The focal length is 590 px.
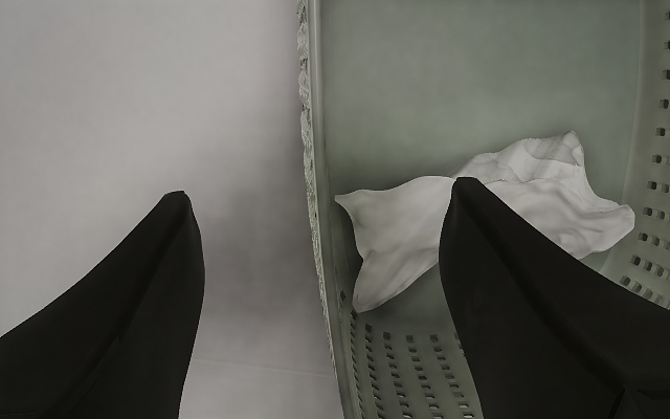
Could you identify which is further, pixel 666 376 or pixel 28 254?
pixel 28 254

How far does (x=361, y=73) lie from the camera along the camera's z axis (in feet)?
0.685

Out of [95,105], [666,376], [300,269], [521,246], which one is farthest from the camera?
[300,269]

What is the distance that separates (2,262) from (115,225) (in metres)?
0.041

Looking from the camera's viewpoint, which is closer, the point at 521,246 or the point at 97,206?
the point at 521,246

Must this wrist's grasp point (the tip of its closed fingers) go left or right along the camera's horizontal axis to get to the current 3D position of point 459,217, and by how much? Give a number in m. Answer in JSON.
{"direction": "right", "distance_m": 0.026}

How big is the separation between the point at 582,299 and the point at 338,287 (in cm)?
14.4

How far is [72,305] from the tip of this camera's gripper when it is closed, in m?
0.056

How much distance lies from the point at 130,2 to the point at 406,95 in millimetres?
100

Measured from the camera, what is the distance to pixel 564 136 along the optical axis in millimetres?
224

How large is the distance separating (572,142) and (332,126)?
91mm

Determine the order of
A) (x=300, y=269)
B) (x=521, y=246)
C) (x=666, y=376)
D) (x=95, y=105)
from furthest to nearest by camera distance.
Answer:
(x=300, y=269) > (x=95, y=105) > (x=521, y=246) > (x=666, y=376)

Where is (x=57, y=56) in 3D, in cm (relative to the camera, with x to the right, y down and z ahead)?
(-9.3, -5.1, 19.6)

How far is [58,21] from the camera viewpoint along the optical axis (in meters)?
0.194

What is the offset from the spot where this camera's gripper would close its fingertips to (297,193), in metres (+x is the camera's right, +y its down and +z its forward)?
(-0.011, -0.009, 0.097)

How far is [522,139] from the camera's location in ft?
0.736

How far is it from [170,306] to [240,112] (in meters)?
0.123

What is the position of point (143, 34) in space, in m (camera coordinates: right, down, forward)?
(-0.065, -0.059, 0.199)

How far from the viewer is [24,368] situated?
65mm

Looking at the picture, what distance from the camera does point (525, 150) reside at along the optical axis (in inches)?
8.69

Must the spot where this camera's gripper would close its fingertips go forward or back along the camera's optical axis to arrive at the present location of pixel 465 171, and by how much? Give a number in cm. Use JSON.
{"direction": "forward", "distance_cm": 9.2}

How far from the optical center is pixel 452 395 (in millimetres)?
203

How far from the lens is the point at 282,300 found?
9.05 inches

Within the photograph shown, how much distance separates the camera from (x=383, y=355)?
216 mm

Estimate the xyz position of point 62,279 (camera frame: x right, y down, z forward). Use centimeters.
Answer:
(-9.9, 2.5, 21.4)

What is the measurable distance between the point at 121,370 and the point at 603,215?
0.176 m

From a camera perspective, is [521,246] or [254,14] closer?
[521,246]
